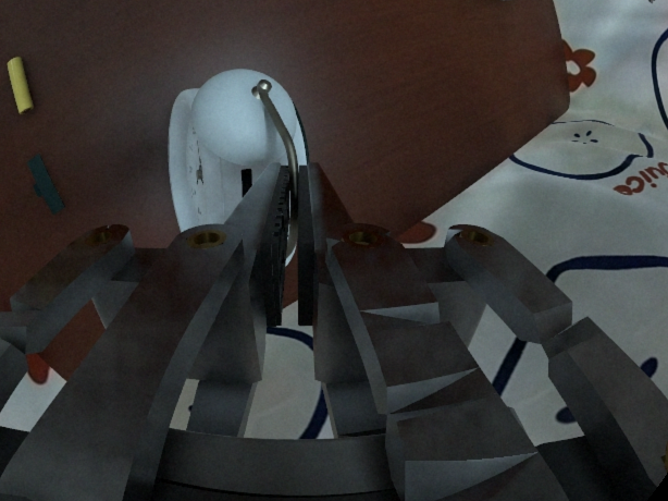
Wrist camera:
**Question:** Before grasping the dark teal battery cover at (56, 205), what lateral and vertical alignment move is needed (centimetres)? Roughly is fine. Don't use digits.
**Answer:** twenty-one centimetres to the left; three centimetres down

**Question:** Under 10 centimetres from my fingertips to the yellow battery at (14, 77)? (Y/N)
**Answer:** N

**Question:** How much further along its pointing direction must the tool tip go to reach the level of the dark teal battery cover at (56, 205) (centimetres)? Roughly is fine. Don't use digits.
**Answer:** eight centimetres

